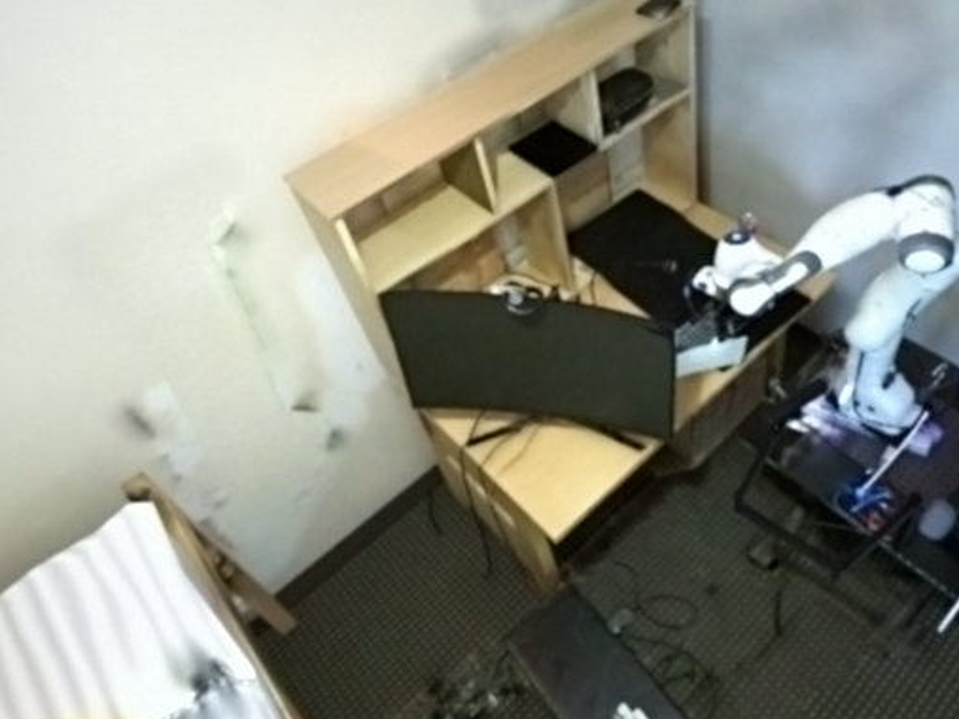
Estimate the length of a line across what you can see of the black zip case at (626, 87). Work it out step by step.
True span ≈ 16.2 cm
Edges: (624, 68), (631, 121)
Apparent span = sqrt((631 - 624)^2 + (121 - 68)^2) = 53 px
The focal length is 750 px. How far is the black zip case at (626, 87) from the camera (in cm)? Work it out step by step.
Distance = focal length * true span / apparent span = 750 * 16.2 / 53 = 229.2 cm
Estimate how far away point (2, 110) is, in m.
1.415
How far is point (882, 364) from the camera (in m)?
1.864
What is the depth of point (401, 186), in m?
2.085
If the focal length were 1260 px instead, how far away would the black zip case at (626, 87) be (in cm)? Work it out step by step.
Distance = focal length * true span / apparent span = 1260 * 16.2 / 53 = 385.1 cm
